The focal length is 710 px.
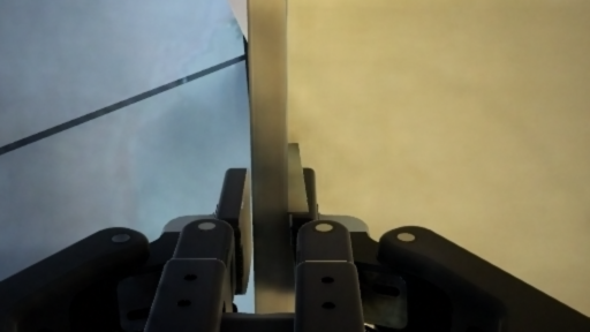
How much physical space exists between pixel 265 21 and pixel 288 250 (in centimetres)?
5.8

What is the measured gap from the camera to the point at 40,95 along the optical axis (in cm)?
104.7

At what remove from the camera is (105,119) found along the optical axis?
3.800 feet

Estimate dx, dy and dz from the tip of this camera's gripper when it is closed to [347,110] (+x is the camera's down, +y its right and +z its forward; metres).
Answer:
(-0.027, 0.023, 0.006)

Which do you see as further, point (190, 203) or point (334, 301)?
point (190, 203)

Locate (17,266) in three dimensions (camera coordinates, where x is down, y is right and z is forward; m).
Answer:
(0.152, -0.418, 1.065)

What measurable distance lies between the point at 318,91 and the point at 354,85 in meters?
0.01

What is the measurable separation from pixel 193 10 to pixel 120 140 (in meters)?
0.28

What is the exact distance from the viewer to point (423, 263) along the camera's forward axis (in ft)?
0.49

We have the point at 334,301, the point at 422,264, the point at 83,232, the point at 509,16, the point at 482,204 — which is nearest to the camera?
the point at 334,301

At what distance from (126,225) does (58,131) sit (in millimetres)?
228

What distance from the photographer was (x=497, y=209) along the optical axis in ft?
0.76

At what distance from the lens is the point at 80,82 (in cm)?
110.3

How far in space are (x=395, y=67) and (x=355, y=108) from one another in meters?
0.02

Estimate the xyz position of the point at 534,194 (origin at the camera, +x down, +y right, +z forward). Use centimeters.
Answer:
(0.9, 7.7, 22.9)

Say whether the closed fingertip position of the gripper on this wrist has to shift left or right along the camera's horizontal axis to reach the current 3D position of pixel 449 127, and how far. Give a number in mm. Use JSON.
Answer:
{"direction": "right", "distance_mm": 55}

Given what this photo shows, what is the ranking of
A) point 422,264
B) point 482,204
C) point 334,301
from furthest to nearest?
1. point 482,204
2. point 422,264
3. point 334,301

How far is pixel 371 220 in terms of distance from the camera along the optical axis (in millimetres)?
230

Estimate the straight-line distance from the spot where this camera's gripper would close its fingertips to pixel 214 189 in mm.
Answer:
1229

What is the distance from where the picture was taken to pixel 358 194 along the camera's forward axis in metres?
0.23

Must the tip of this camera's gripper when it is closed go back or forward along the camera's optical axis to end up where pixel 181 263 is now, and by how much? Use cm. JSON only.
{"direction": "back", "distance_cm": 7.0}

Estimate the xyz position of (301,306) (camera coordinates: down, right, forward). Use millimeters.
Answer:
(25, 1, 125)

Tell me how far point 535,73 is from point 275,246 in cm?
9.8

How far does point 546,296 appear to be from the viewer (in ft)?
0.44

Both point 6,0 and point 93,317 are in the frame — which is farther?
point 6,0

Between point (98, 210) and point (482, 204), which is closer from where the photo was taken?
point (482, 204)

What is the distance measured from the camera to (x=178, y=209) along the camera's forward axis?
4.411ft
